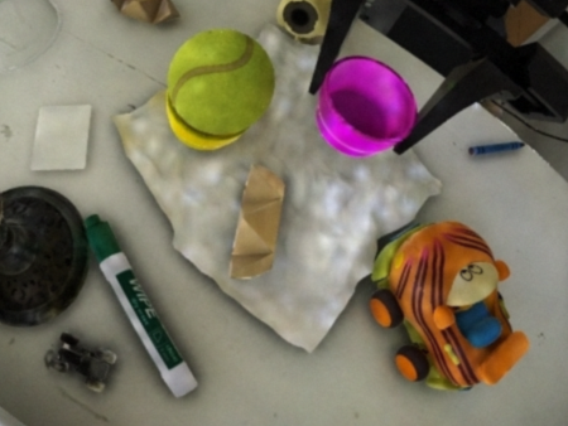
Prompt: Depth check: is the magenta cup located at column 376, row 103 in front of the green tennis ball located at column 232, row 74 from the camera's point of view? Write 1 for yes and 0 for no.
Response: 0

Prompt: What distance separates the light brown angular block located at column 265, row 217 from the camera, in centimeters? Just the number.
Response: 24.3

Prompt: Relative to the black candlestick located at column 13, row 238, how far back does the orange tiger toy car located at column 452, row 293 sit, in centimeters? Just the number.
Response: 4.2

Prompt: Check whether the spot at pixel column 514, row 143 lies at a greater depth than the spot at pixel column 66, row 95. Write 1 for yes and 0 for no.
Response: 1

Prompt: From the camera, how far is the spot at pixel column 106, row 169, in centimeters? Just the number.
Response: 25.7

